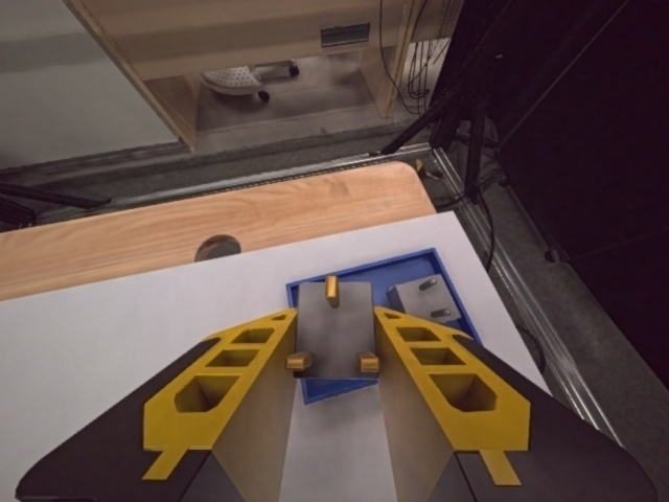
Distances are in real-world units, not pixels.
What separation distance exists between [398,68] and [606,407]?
156.3cm

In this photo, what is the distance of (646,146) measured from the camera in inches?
20.56

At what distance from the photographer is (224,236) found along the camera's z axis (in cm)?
22.7

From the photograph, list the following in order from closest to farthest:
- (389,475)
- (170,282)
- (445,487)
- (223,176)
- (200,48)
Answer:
(445,487), (389,475), (170,282), (200,48), (223,176)

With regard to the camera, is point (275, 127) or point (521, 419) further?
point (275, 127)

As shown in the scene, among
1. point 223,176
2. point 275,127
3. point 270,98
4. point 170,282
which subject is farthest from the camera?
point 270,98

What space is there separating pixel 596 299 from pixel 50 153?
2.512 m

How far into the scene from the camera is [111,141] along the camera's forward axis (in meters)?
0.991

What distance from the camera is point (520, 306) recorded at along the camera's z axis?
29.10 inches

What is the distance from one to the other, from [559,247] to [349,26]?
122.1 cm

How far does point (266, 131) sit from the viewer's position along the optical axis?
1176 mm

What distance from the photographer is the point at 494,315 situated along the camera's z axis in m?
0.163

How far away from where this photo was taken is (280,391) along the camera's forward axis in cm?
6.2

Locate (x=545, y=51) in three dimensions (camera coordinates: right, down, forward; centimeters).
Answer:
(87.2, -82.4, 81.3)

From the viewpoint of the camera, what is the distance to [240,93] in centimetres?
118.7

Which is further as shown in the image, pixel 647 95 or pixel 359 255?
pixel 647 95

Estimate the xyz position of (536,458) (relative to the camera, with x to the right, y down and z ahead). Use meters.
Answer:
(0.029, 0.030, 0.028)

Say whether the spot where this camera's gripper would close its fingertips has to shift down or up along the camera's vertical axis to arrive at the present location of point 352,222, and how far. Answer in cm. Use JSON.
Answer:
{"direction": "up", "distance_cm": 6.4}

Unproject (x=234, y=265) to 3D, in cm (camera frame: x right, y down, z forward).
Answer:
(-9.4, 1.3, 18.5)

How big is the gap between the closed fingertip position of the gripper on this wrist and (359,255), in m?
0.099

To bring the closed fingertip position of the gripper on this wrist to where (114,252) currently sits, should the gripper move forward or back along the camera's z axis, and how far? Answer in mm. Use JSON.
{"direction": "forward", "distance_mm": 121}

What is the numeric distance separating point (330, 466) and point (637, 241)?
106.3 cm

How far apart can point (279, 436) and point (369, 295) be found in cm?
5.5

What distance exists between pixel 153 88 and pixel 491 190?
1.655 metres

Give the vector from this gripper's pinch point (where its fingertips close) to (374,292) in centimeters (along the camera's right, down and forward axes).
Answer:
(3.4, 0.4, 7.5)

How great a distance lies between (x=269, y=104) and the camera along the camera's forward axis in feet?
4.192

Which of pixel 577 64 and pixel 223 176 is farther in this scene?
pixel 223 176
